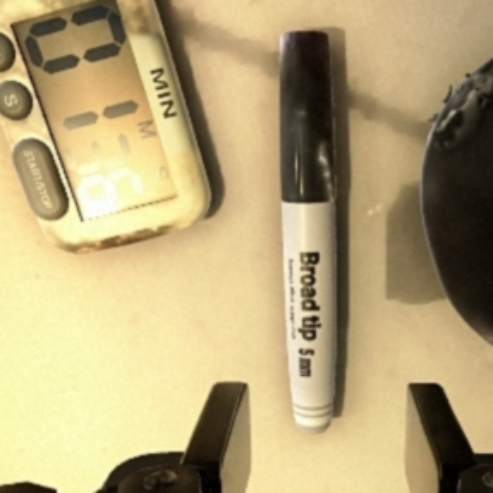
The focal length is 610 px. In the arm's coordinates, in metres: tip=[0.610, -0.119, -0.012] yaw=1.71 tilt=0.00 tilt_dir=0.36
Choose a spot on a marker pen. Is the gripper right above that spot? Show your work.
Marker pen: pixel (316, 165)
Where the gripper would land: (322, 313)
Gap right in the picture ≈ -0.001 m
Gap up in the picture ≈ 0.050 m
Picture right, in the arm's axes = (cos(yaw), sin(yaw)) = (cos(1.71), sin(1.71)) = (-0.139, 0.990)
Picture up, in the arm's axes = (-sin(yaw), cos(yaw)) = (-0.990, -0.139)
Move = gap right × picture right + gap up × picture up = -0.001 × (-0.139, 0.990) + 0.050 × (-0.990, -0.139) = (-0.049, -0.008) m
Target = tip + move = (0.610, -0.119) + (-0.049, -0.008) = (0.561, -0.127) m
Length of the move = √((-0.049)² + (-0.008)²) = 0.050 m
Lined up (within 0.02 m)? 0.050 ≥ 0.02, so no
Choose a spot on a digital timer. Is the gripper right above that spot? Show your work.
Digital timer: pixel (67, 55)
Where the gripper would land: (322, 313)
Gap right in the picture ≈ -0.080 m
Gap up in the picture ≈ 0.084 m
Picture right, in the arm's axes = (cos(yaw), sin(yaw)) = (cos(1.71), sin(1.71)) = (-0.139, 0.990)
Picture up, in the arm's axes = (-sin(yaw), cos(yaw)) = (-0.990, -0.139)
Move = gap right × picture right + gap up × picture up = -0.080 × (-0.139, 0.990) + 0.084 × (-0.990, -0.139) = (-0.072, -0.091) m
Target = tip + move = (0.610, -0.119) + (-0.072, -0.091) = (0.538, -0.210) m
Length of the move = √((-0.072)² + (-0.091)²) = 0.116 m
Lined up (within 0.02 m)? 0.116 ≥ 0.02, so no
